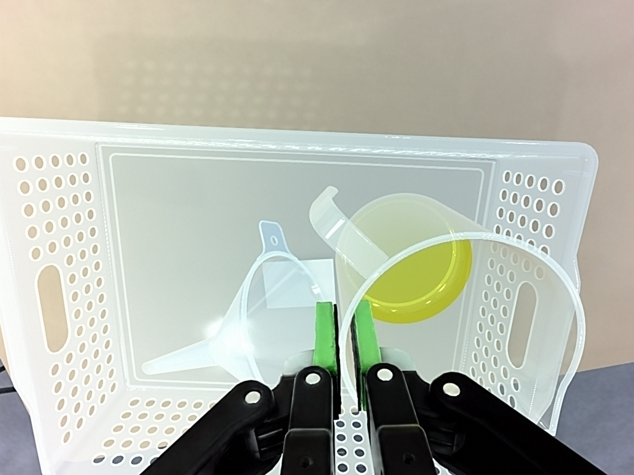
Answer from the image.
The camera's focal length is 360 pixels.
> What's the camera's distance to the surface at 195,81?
228 mm
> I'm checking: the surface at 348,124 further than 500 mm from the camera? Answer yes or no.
No
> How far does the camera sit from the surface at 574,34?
221 mm
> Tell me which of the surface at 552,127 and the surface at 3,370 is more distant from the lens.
The surface at 3,370
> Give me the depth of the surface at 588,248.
257 mm
